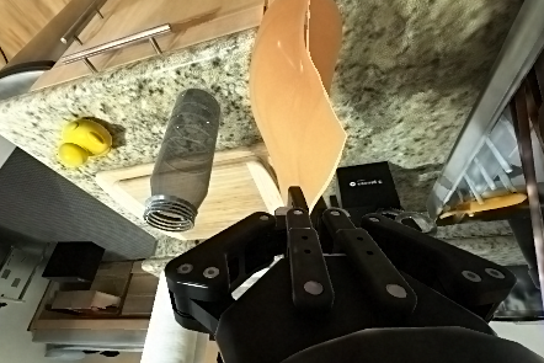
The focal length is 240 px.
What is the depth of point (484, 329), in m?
0.071
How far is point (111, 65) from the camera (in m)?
0.424
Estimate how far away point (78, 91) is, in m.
0.365
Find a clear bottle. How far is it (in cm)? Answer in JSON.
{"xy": [179, 193], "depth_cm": 26.7}
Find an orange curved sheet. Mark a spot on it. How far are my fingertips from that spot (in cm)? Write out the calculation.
Where the fingertips would meet: pixel (303, 198), depth ≈ 17.2 cm
Orange curved sheet: pixel (278, 108), depth ≈ 14.2 cm
Forward = object depth - fingertip depth = 14.2 - 17.2 = -3.0 cm
Right of the fingertips ≈ -1.8 cm
Down from the fingertips ≈ -5.1 cm
Distance = sqrt(forward^2 + right^2 + down^2) = sqrt((-3.0)^2 + (-1.8)^2 + (-5.1)^2) = 6.2 cm
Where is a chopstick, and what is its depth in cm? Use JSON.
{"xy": [522, 124], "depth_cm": 24.8}
